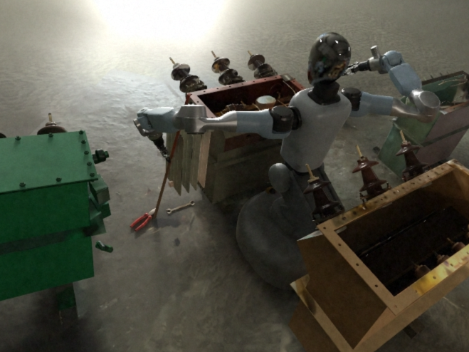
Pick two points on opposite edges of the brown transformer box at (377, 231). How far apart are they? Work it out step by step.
Actual span ≈ 101.6 cm
Edges: (289, 327), (440, 164)
Span in pixels = sqrt((440 - 289)^2 + (327 - 164)^2) = 222 px
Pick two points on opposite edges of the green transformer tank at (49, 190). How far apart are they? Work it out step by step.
Actual span ≈ 77.5 cm
Edges: (49, 113), (49, 288)
Span in pixels = 288 - 113 = 175 px
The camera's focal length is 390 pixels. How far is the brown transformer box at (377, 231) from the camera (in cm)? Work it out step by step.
Depth = focal length * actual span / span in pixels = 390 * 101.6 / 222 = 178.5 cm
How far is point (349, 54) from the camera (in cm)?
153.1
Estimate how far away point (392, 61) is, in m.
1.957
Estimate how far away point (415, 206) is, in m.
1.982
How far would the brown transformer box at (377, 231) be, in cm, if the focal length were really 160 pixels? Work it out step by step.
Depth = focal length * actual span / span in pixels = 160 * 101.6 / 222 = 73.2 cm
